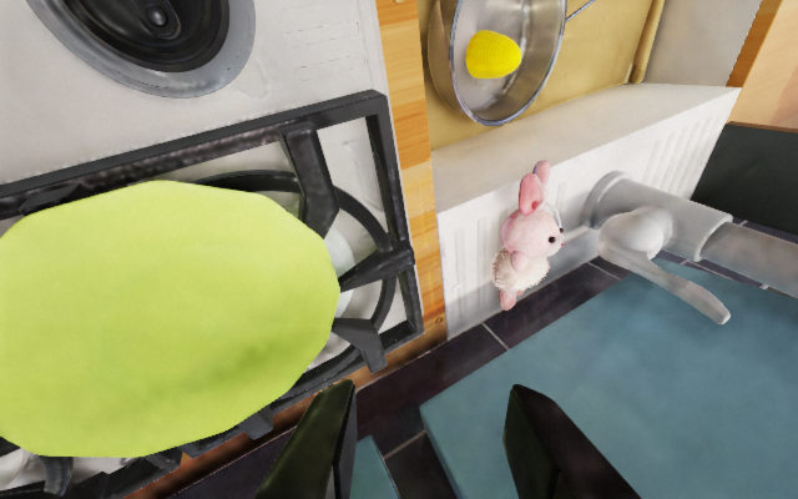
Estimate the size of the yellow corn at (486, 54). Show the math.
Physical span ≈ 4.0 cm
Edge pixels: (466, 54), (520, 54)
Span in pixels = 520 - 466 = 54 px
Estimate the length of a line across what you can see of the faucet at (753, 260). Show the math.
Physical span ≈ 2.5 cm
Edge pixels: (747, 276), (765, 234)
Span in pixels = √((765 - 747)² + (276 - 234)²) = 46 px
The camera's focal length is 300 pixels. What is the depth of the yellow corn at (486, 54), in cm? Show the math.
Depth = focal length × physical span / span in pixels = 300 × 4.0 / 54 = 22.2 cm
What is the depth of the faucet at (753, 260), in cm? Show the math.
Depth = focal length × physical span / span in pixels = 300 × 2.5 / 46 = 16.3 cm
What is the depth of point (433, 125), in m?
0.25
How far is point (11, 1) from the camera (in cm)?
7.0
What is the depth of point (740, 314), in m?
0.18
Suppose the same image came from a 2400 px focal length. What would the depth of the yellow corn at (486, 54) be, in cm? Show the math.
Depth = focal length × physical span / span in pixels = 2400 × 4.0 / 54 = 177.8 cm
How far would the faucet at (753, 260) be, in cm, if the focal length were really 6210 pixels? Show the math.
Depth = focal length × physical span / span in pixels = 6210 × 2.5 / 46 = 337.5 cm
